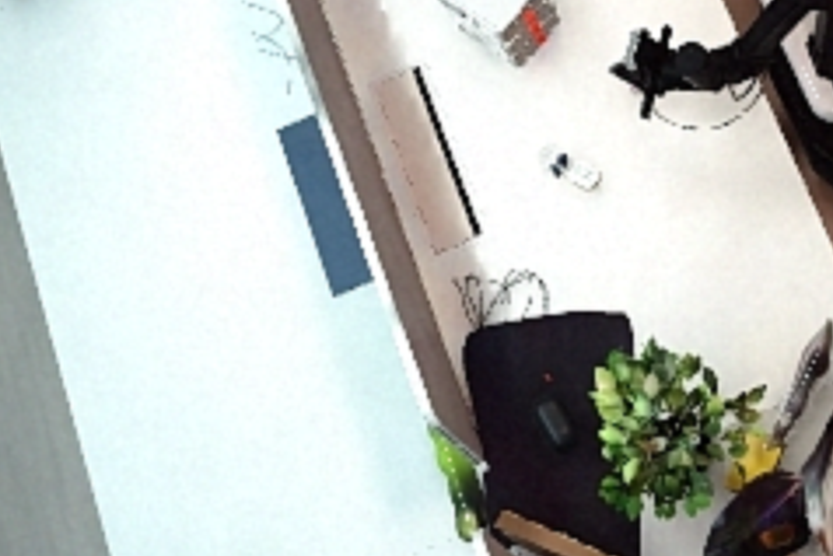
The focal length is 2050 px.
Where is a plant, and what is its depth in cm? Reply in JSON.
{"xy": [659, 407], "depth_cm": 336.4}
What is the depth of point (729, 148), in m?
3.670
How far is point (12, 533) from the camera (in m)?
4.632
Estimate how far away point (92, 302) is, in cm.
390.6
